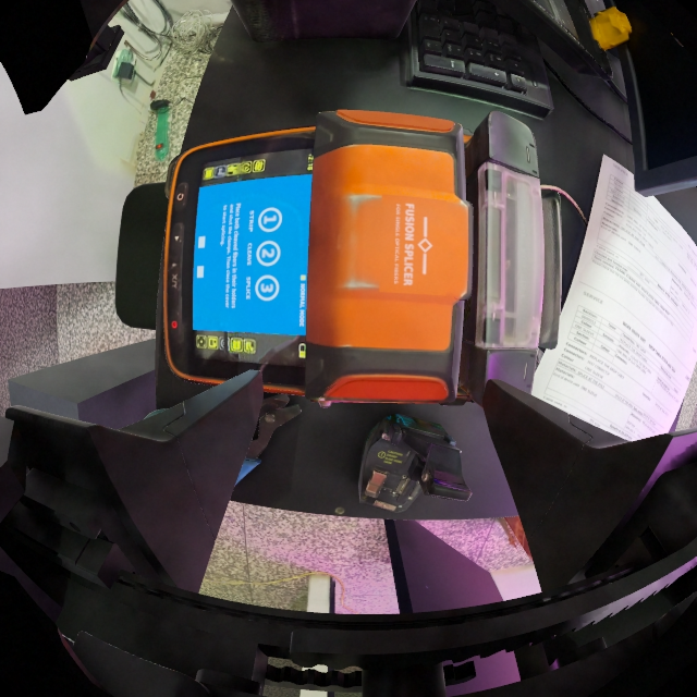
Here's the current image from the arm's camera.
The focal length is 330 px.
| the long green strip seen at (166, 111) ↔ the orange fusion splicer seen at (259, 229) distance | 47.5in. |
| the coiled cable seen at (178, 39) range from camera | 29.2in. |
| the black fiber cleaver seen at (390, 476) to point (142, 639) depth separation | 8.1in. |
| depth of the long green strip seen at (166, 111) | 33.0in. |
